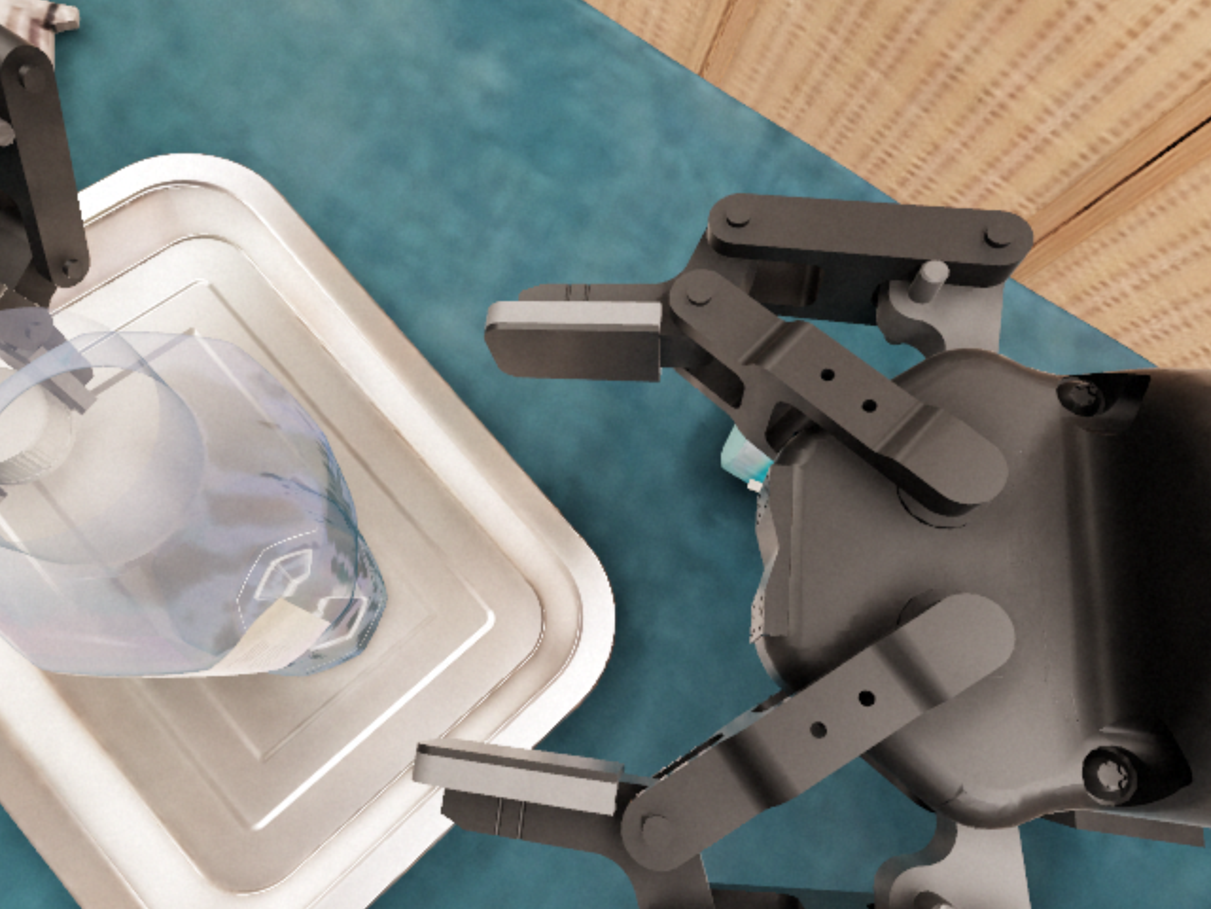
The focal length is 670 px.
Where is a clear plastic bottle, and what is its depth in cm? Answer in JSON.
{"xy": [197, 485], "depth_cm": 8.9}
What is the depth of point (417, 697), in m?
0.24
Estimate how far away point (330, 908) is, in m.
0.21
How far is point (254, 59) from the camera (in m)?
0.29
